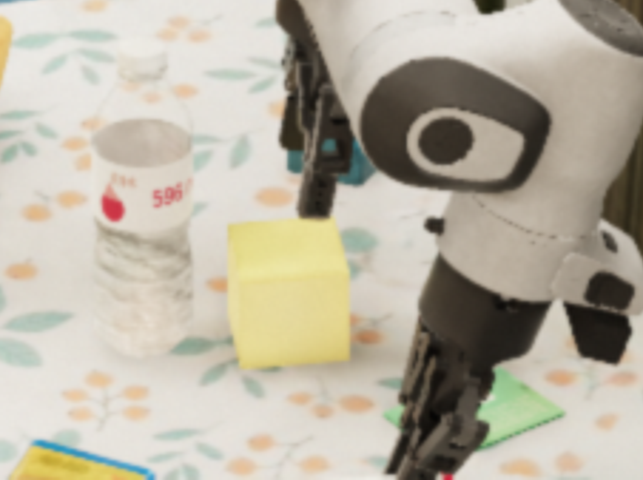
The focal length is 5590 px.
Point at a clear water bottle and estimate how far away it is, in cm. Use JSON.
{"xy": [140, 143], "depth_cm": 354.8}
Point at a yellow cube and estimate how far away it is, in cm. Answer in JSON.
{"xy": [277, 268], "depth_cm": 359.2}
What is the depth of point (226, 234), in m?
3.766
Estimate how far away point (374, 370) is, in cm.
361.0
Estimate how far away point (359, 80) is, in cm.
325.9
